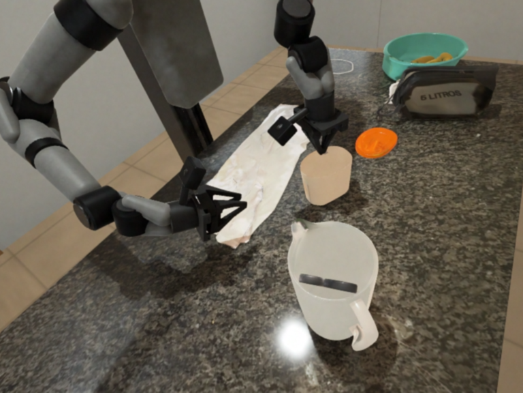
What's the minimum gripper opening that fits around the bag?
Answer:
about 14.4 centimeters
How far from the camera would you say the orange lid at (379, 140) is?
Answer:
about 80.7 centimeters
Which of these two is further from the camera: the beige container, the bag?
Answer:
the bag
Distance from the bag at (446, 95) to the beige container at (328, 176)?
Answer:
about 44.7 centimeters
